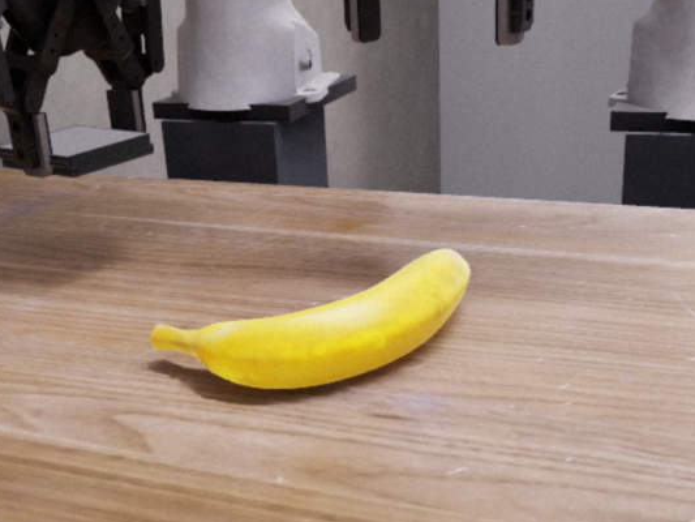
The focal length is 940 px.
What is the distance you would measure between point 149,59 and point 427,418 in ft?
1.059

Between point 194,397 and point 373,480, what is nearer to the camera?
point 373,480

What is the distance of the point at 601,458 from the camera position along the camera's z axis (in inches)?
14.00

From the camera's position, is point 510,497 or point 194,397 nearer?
point 510,497

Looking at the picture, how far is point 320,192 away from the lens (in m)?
0.730

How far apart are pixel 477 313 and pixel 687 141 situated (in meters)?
0.459

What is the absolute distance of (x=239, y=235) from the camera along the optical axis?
63.7 cm

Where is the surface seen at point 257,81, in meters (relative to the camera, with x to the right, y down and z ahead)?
(-0.097, -0.194, 1.018)

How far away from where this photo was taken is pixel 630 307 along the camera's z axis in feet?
1.608

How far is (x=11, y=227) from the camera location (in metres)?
0.681

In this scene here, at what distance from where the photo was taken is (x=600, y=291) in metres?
0.512

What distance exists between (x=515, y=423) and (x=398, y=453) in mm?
53

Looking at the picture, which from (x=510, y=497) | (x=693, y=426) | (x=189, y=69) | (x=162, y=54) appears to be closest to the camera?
(x=510, y=497)

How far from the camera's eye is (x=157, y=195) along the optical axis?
2.449 feet

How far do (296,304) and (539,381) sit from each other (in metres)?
0.152

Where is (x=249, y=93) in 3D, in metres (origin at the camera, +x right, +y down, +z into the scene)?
(-0.106, -0.181, 1.017)

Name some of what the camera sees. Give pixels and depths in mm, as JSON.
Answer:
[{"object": "banana", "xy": [359, 341], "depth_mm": 412}]

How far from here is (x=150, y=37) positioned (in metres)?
0.591
